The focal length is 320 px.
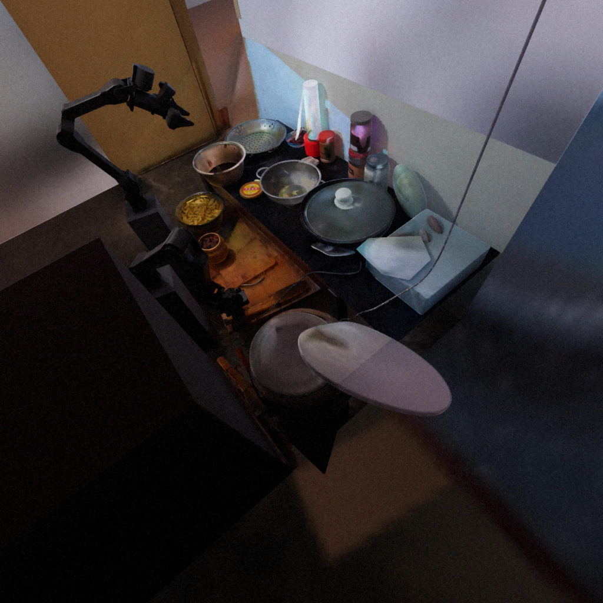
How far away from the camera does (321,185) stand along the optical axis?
4.025 feet

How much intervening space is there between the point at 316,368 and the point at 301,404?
12.7 cm

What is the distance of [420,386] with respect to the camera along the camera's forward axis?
0.794 meters

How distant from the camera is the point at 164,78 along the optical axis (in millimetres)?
2110

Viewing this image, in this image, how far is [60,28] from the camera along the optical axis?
1.707 m

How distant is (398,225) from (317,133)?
1.961ft

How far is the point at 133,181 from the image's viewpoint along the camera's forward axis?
1315 millimetres

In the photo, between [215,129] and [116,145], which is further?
[215,129]

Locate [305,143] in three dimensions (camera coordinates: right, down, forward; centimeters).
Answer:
(2.0, -72.4, 145.1)

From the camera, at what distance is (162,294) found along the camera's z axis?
1.155 metres

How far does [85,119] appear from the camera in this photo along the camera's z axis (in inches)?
79.57

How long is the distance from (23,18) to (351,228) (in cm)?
205.9

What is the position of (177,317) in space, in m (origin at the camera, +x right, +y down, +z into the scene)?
(-0.498, 0.063, 1.274)

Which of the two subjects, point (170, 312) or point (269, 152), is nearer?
point (170, 312)

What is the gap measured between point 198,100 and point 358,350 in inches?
92.14

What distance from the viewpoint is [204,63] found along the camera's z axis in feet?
7.225

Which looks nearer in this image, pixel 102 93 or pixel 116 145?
pixel 102 93
